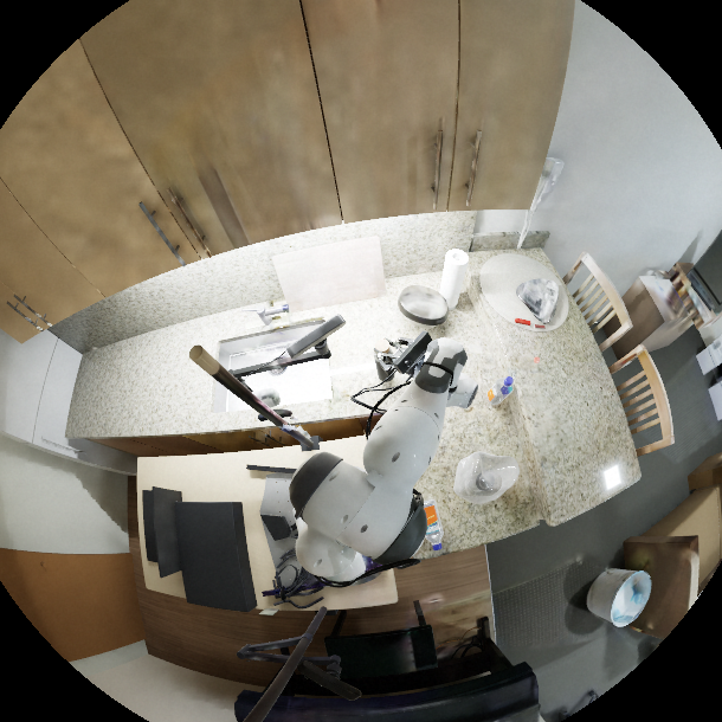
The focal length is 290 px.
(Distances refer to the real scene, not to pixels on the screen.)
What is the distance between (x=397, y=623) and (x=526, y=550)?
3.240 ft

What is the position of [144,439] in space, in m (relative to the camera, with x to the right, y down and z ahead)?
(-1.219, 0.454, 1.281)

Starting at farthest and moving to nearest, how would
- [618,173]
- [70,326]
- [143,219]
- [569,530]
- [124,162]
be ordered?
[569,530]
[70,326]
[618,173]
[143,219]
[124,162]

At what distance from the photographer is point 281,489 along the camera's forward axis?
1026 millimetres

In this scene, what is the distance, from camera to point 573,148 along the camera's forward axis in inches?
28.53

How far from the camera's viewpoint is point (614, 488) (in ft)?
2.352

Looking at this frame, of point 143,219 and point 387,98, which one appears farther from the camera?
point 143,219

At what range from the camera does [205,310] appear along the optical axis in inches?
53.56

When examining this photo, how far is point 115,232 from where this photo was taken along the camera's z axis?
0.535m

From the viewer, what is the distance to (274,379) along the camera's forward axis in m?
1.386

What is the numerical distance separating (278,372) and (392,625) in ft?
5.925

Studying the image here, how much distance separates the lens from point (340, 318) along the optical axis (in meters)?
0.769

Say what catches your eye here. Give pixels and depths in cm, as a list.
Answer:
- clear plastic bag [491,478]: 79.3 cm
- cutting board [339,279]: 123.7 cm
- round placemat [503,302]: 110.4 cm
- cupboard door [373,60]: 33.0 cm

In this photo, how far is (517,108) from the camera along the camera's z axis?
16.04 inches

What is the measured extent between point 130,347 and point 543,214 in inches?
94.02

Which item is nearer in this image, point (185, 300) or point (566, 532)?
point (185, 300)

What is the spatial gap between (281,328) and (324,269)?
0.347 m

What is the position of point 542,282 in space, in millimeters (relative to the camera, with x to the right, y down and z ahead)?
(822, -350, 1098)
